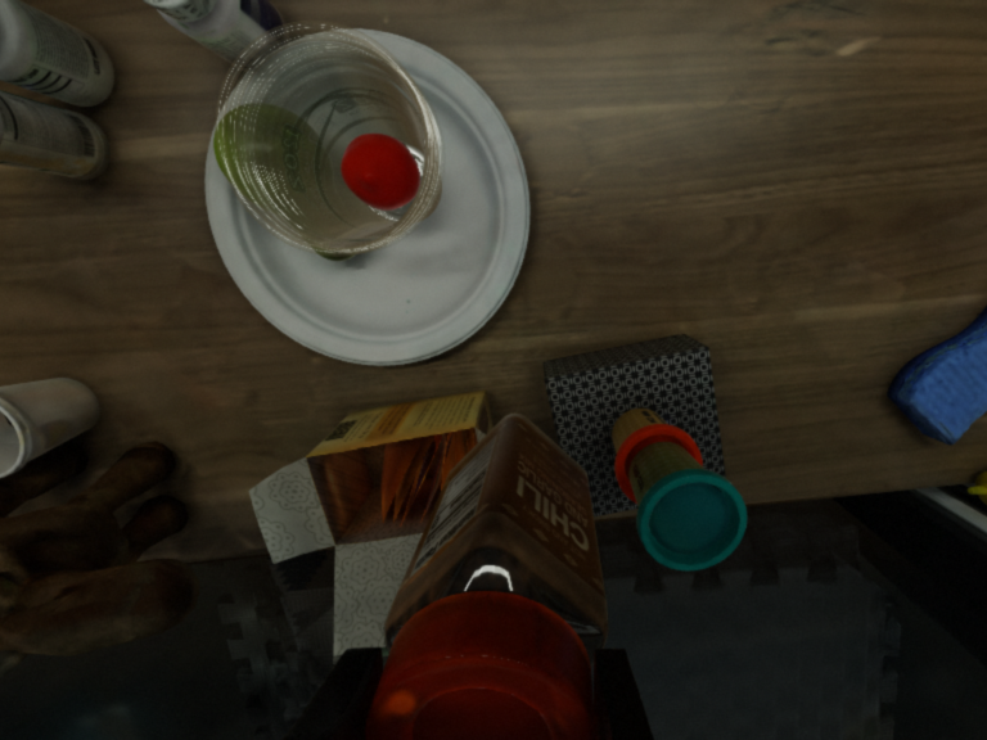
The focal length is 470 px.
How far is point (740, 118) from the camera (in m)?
0.335
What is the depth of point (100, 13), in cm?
30.4
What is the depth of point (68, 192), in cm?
32.9
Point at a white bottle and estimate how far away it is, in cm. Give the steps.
Location: (61, 67)
Opposite edges: (27, 88), (51, 15)
Span in the image = sqrt((51 - 27)**2 + (88 - 15)**2) = 77 px
Real span ~ 4.5 cm
Depth = focal length * real span / span in the image = 470 * 4.5 / 77 = 27.5 cm
